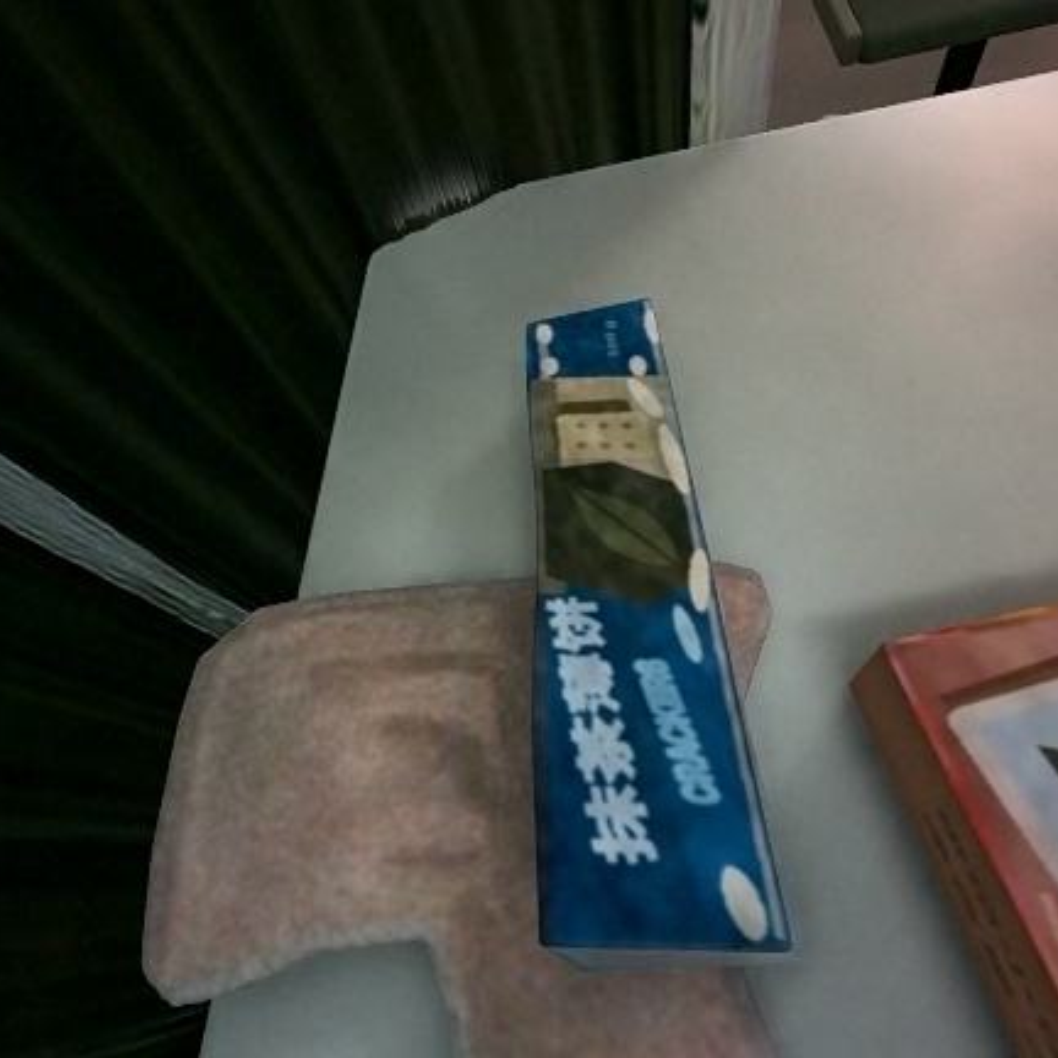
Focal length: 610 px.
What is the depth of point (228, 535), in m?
0.495
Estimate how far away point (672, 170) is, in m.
0.329
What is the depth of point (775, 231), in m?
0.289
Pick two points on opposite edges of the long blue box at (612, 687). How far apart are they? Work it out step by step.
True size: about 20.6 cm
Opposite edges: (528, 323), (677, 967)
Size in pixels = sqrt((677 - 528)^2 + (967 - 323)^2) = 661 px
